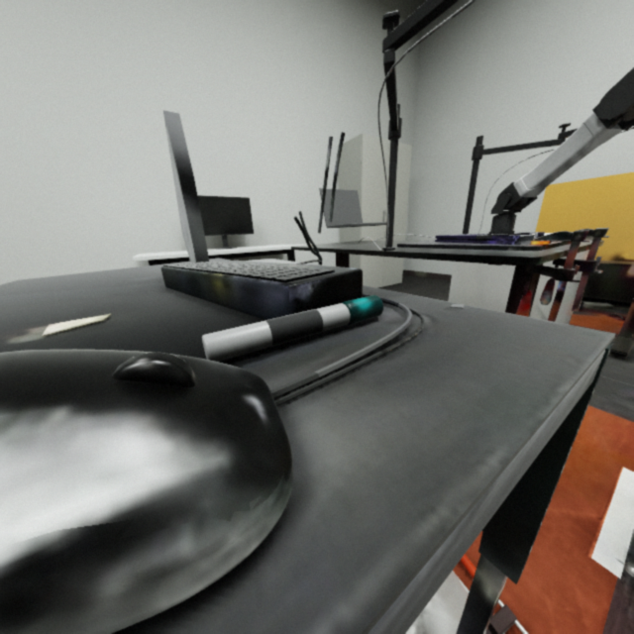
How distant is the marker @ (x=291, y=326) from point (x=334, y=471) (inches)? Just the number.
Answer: 3.4
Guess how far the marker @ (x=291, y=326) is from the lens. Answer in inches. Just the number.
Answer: 5.5
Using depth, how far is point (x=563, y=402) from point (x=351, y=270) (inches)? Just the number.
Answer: 5.7
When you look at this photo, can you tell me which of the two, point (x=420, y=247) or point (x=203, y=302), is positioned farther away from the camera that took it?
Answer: point (x=420, y=247)
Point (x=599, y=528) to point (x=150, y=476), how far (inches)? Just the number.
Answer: 45.9
